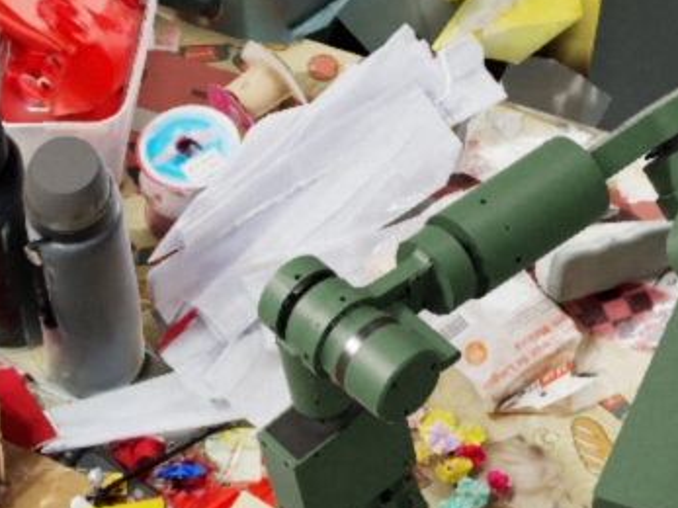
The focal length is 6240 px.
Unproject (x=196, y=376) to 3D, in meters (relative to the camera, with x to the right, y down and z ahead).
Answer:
(-0.101, 0.087, 4.438)

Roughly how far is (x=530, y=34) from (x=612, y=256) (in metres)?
0.386

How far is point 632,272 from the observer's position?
4480mm

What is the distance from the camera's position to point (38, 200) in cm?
427.1

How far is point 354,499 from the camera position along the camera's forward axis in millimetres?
4163

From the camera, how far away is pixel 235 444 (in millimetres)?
4425

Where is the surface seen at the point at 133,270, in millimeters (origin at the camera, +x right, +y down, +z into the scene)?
(-144, 12, 4384)

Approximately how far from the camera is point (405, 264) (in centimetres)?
400.4

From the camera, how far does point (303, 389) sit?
4.059 m

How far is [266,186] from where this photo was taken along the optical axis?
4.469 meters

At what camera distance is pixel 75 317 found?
436.4 cm

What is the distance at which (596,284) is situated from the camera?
4.468 metres

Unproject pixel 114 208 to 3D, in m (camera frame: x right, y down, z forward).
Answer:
(-0.154, -0.032, 4.303)
